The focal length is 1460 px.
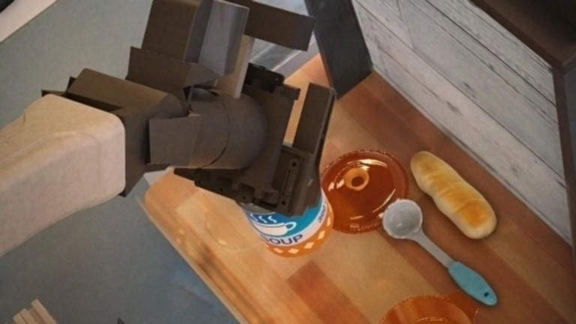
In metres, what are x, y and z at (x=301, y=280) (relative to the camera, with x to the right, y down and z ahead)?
(0.011, 0.103, 1.274)

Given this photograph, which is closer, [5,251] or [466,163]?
[5,251]

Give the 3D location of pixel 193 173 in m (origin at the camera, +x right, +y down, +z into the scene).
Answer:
(-0.071, 0.009, 1.105)

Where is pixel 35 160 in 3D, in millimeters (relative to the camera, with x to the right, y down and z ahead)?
(-147, -1, 850)

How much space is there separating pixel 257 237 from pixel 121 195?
396mm

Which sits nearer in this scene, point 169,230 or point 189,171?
point 189,171

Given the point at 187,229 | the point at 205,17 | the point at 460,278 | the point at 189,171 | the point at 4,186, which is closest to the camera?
the point at 4,186

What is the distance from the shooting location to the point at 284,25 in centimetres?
103.3

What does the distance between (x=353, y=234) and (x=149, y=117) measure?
400mm

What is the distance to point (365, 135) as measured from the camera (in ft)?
4.39

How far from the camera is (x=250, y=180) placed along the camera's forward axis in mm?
1081

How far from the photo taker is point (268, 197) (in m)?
1.08

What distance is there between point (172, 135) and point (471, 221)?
38.1cm

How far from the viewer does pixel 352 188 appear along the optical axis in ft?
4.20

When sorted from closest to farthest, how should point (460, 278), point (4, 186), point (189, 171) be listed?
point (4, 186), point (189, 171), point (460, 278)

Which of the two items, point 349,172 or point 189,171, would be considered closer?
point 189,171

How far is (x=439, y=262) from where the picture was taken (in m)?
1.25

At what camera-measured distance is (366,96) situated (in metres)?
1.36

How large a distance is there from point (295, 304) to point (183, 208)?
15.6cm

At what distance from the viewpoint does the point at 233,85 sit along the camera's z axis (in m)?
1.05

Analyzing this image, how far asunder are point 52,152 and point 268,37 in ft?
0.76

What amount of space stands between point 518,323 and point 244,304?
0.791 ft

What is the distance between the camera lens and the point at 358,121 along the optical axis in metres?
1.35
